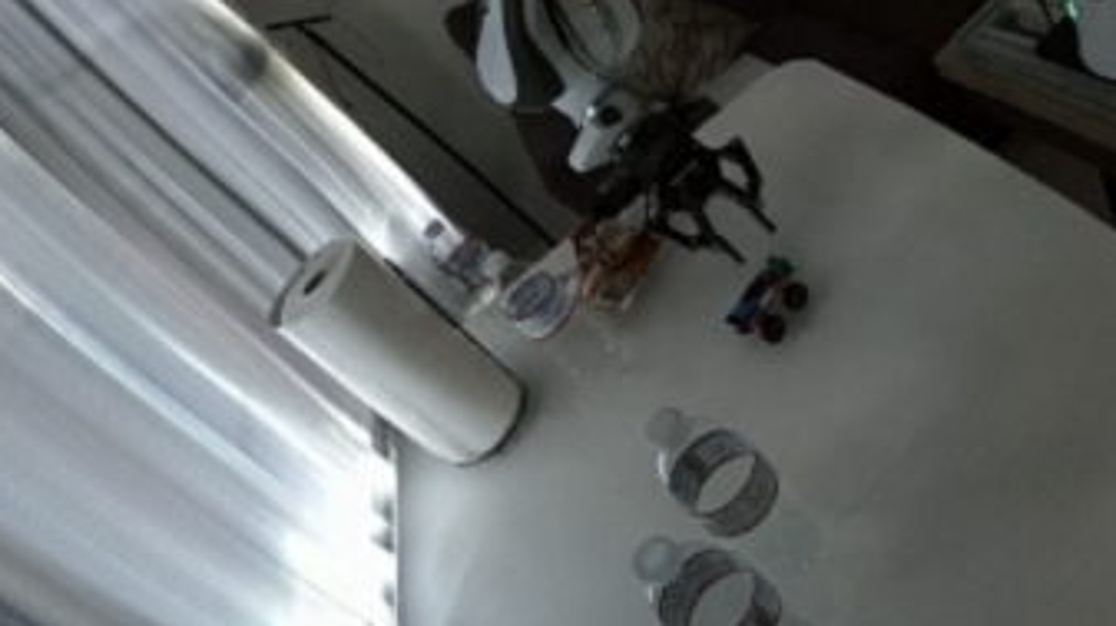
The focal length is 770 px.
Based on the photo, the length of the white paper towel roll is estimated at 30 cm.
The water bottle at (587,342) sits 81 cm from the camera.
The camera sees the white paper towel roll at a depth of 86 cm.
